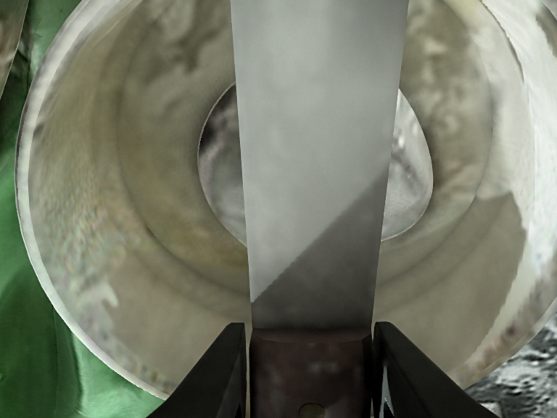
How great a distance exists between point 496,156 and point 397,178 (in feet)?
0.091

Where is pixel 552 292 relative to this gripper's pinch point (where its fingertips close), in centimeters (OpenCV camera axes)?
(5.2, -0.9, 1.0)

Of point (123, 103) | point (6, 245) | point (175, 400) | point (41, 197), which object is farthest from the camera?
point (6, 245)

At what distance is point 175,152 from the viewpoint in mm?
153

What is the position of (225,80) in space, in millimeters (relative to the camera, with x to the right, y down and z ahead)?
(-13, -31, 144)

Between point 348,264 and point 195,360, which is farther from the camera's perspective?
point 195,360

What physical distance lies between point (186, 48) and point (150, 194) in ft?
0.130

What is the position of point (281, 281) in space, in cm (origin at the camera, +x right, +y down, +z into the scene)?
(0.1, 1.2, 9.9)

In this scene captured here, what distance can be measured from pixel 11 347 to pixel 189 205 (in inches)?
3.51

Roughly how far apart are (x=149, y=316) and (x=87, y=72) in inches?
2.42

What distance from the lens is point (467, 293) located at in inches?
5.96

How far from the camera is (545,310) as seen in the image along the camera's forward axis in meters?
0.128

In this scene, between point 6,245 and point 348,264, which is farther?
point 6,245

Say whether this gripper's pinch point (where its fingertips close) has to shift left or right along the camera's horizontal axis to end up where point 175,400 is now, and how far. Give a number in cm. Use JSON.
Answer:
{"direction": "left", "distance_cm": 2.0}

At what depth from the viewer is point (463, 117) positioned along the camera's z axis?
148 millimetres

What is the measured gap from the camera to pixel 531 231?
137 millimetres

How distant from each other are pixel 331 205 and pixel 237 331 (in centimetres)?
3.1

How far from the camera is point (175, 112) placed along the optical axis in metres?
0.148

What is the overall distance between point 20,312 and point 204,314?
0.238ft

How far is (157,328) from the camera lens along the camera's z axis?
150mm

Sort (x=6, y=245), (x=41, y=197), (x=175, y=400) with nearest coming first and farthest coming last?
(x=175, y=400), (x=41, y=197), (x=6, y=245)

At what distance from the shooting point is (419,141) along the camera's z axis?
5.77 inches

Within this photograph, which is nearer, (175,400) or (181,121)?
(175,400)

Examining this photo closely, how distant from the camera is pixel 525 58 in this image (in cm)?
12.5

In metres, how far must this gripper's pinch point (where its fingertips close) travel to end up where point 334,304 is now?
0.019

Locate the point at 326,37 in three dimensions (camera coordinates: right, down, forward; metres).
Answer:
(0.006, -0.023, 0.080)

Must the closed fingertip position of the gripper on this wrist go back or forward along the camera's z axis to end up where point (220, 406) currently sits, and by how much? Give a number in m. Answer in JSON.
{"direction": "back", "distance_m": 0.037}
